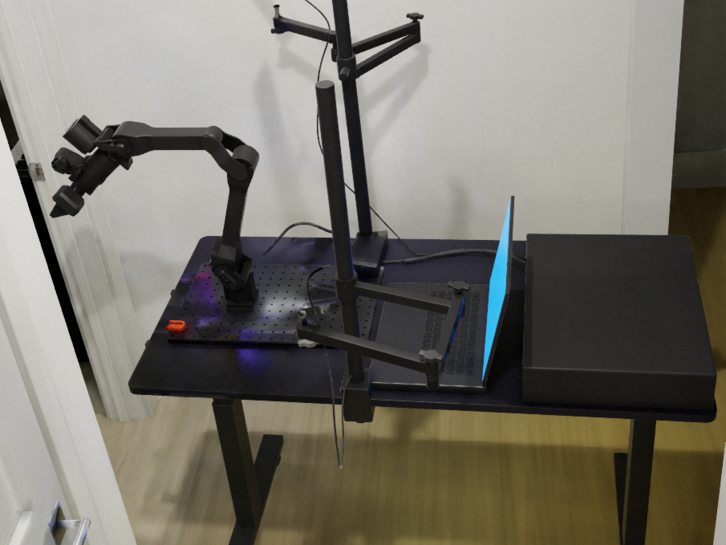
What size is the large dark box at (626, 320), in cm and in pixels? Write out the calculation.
Physical span ≈ 35.5 cm
Edge pixels: (523, 317), (706, 323)
Span in pixels = √((706 − 523)² + (323 − 317)²) = 183 px
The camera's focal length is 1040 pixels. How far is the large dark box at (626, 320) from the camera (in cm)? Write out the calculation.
Distance from the camera = focal length × physical span / span in pixels = 1040 × 35.5 / 183 = 201.7 cm
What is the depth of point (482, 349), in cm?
217.6
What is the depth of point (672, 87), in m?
2.567
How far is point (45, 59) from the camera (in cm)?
267.9
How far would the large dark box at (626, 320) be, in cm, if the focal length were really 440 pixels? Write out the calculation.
Distance from the camera = focal length × physical span / span in pixels = 440 × 35.5 / 183 = 85.4 cm
